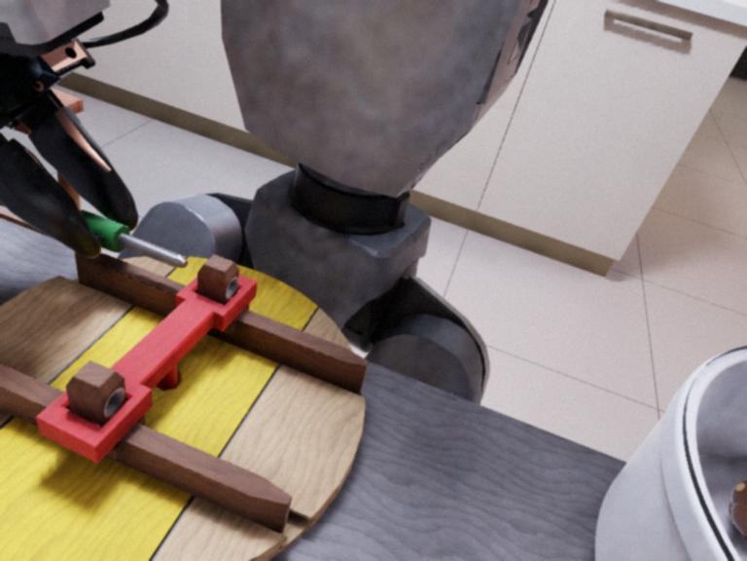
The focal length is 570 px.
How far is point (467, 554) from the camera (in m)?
0.257
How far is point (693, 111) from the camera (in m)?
1.469
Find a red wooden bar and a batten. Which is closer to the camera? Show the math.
Red wooden bar: pixel (151, 357), depth ≈ 25.5 cm
Batten: pixel (335, 368), depth ≈ 29.7 cm
Compare the depths: 25.5 < 29.7
Closer to the camera: red wooden bar
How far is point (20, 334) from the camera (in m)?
0.286
